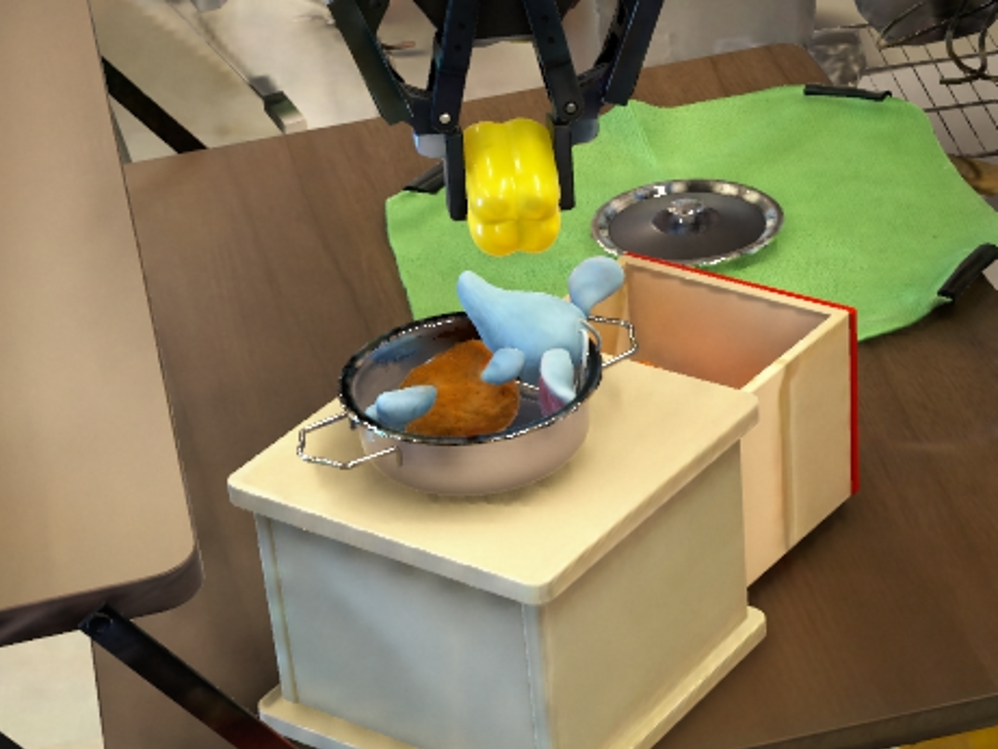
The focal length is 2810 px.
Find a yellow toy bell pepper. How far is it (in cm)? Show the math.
Pixel: (529, 217)
Opposite edges: (465, 190), (558, 184)
Apparent size = √((558 − 465)² + (190 − 184)²) = 93 px
Physical size ≈ 3.8 cm
Distance from the camera = focal length × physical size / apparent size = 2810 × 3.8 / 93 = 114.8 cm
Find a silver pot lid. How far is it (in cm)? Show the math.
Pixel: (685, 228)
Opposite edges: (589, 224), (783, 224)
Apparent size = 783 − 589 = 194 px
Physical size ≈ 9.9 cm
Distance from the camera = focal length × physical size / apparent size = 2810 × 9.9 / 194 = 143.4 cm
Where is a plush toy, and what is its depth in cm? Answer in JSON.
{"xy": [473, 388], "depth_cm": 103.6}
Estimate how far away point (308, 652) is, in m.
1.089
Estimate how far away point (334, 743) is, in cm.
108.7
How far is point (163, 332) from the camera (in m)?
1.409
